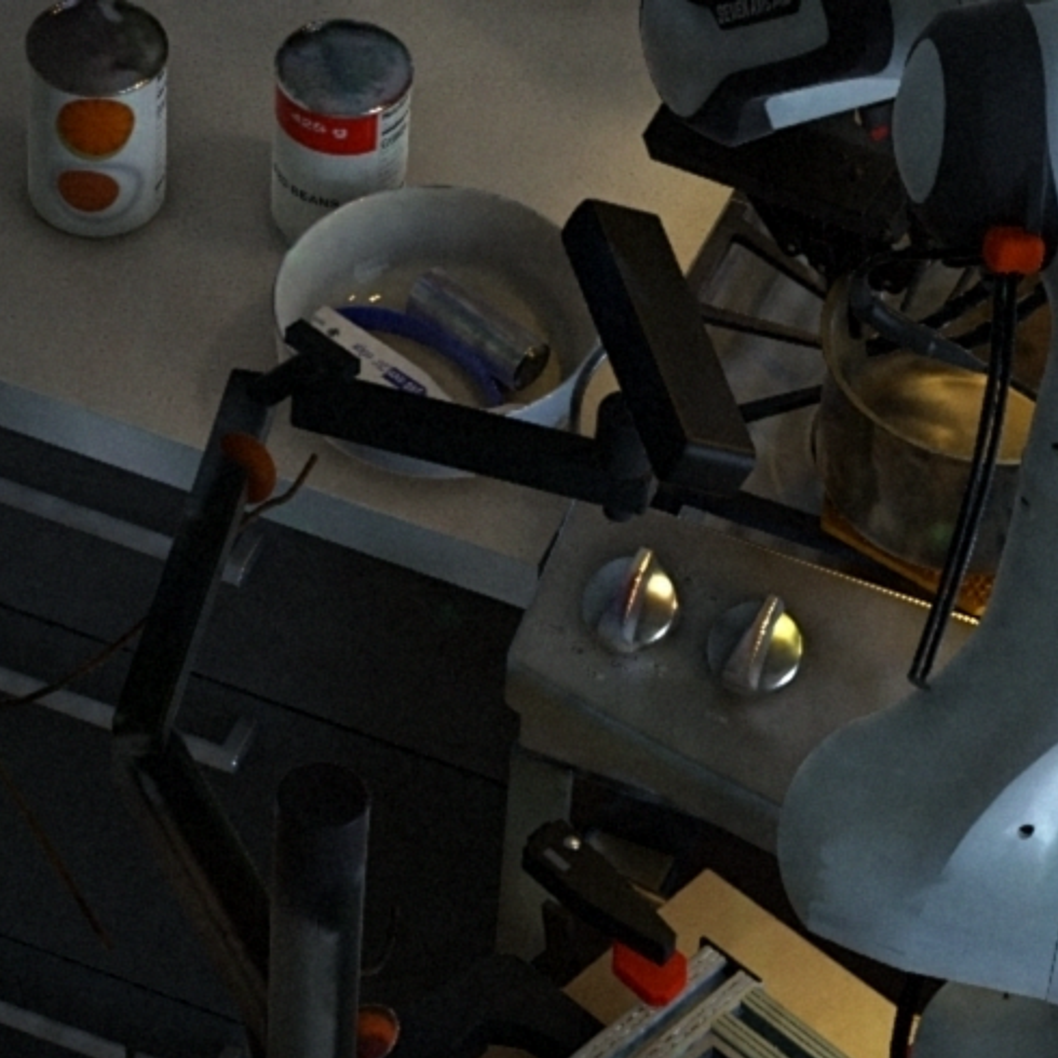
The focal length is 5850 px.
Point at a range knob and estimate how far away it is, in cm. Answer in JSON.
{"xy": [622, 599], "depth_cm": 303.3}
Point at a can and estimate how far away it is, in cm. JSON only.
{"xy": [89, 130], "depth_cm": 315.8}
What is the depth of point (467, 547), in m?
3.11
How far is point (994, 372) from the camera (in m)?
2.37
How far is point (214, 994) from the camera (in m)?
3.52
